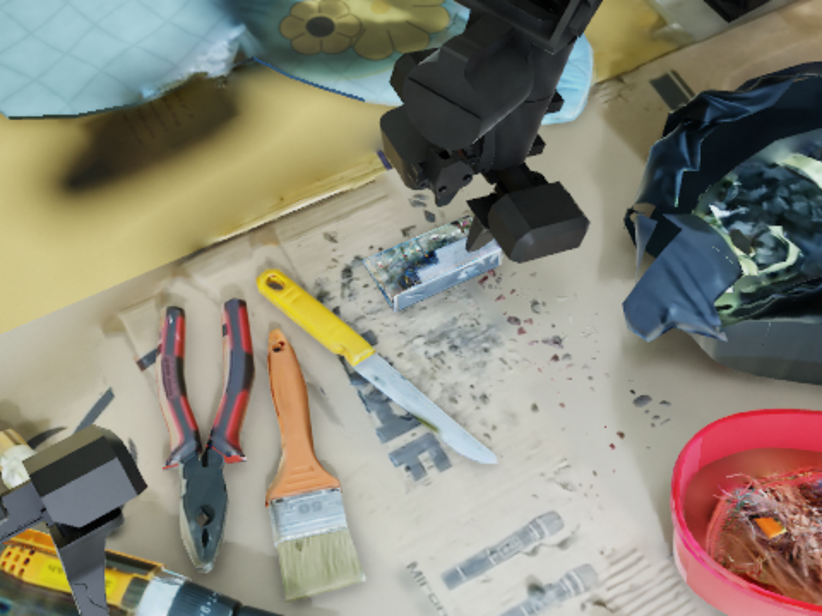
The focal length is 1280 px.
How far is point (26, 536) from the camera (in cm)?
82.0
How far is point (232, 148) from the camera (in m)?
1.08
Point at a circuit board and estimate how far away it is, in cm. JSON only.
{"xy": [447, 255], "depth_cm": 99.6}
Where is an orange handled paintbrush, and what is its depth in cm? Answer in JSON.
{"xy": [300, 503], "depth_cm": 89.1}
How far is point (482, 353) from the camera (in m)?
0.98
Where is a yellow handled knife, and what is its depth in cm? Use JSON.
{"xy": [367, 363], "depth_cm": 96.1}
